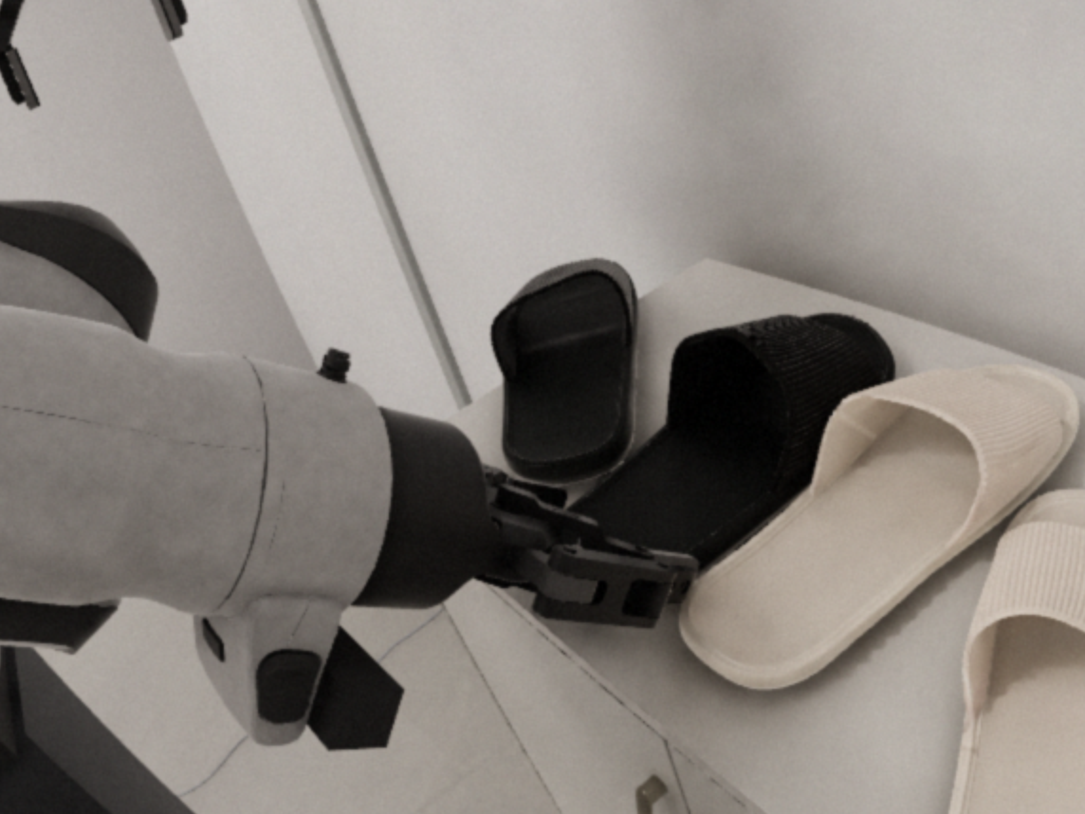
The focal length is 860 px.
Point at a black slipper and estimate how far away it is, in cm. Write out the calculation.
Position in the image: (571, 391)
Opposite edges: (502, 379), (636, 365)
Size in the image = sqrt((636 - 502)^2 + (379 - 365)^2) = 135 px
Real size ≈ 9.2 cm
Distance = focal length * real size / size in the image = 860 * 9.2 / 135 = 58.6 cm
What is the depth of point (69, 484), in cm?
20.1
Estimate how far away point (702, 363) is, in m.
0.481
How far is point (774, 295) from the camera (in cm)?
59.5
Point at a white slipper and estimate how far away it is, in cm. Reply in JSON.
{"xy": [919, 471], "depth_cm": 40.4}
